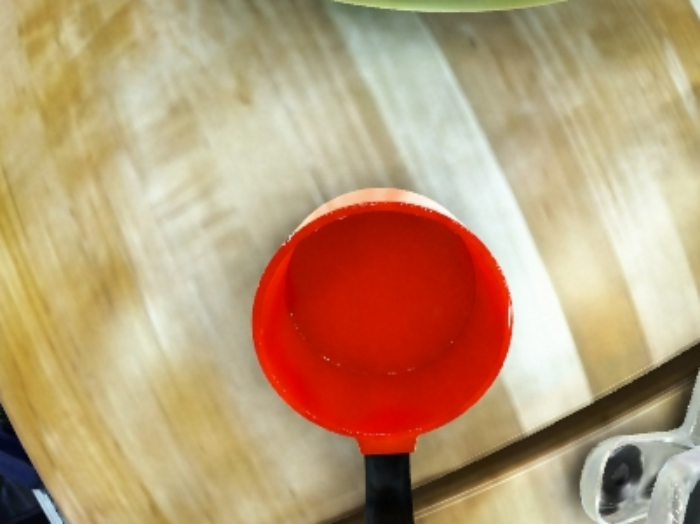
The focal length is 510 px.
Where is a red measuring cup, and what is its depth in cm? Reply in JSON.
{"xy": [370, 298], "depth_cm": 14.7}
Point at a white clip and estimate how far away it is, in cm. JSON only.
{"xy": [695, 510], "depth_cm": 12.4}
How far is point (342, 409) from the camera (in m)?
0.138
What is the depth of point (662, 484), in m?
0.126
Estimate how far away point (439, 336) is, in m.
0.153
